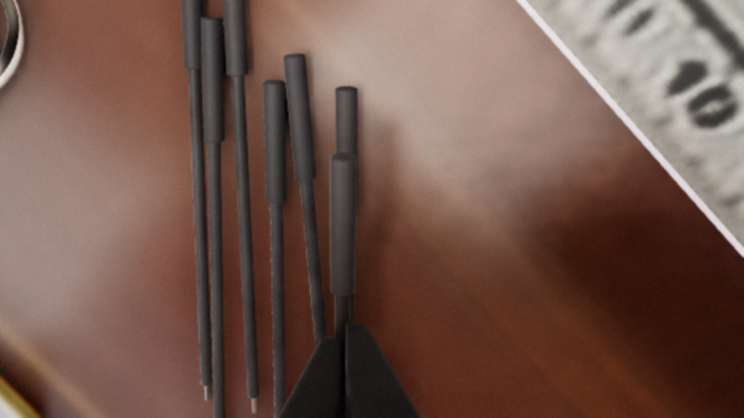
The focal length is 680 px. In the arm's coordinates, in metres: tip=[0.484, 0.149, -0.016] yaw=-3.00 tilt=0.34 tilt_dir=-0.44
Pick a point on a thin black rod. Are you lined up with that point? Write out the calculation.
Thin black rod: pixel (211, 73)
Spot straight below the gripper: (371, 305)
Error right in the picture ≈ -0.028 m
Error up in the picture ≈ 0.042 m
Picture right, in the arm's axes = (cos(yaw), sin(yaw)) = (cos(-3.00), sin(-3.00)) = (-0.990, -0.141)
Picture up, in the arm's axes = (-sin(yaw), cos(yaw)) = (0.141, -0.990)
Move = error right · picture right + error up · picture up = -0.028 · (-0.990, -0.141) + 0.042 · (0.141, -0.990) = (0.034, -0.038) m
New position = tip + move = (0.484, 0.149) + (0.034, -0.038) = (0.518, 0.111) m
Length of the move = √(0.034² + (-0.038)²) = 0.051 m
Lined up (within 0.02 m)? 0.051 ≥ 0.02, so no
